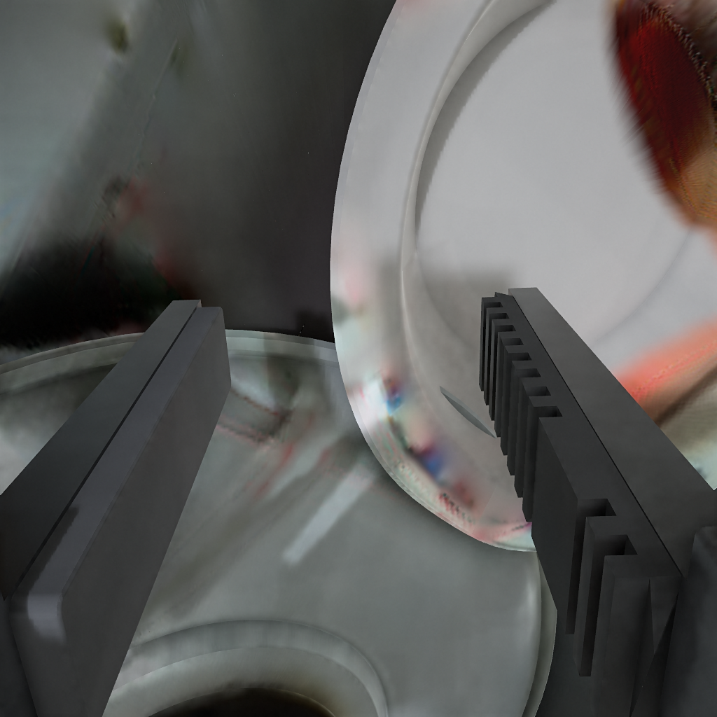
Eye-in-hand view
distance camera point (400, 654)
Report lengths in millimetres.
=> Around 183 mm.
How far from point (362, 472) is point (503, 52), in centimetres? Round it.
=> Around 10 cm.
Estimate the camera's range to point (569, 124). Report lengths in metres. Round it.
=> Around 0.18 m.
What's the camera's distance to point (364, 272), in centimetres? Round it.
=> Around 13 cm.
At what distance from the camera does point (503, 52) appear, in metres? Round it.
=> Around 0.17 m.
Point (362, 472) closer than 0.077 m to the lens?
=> No.
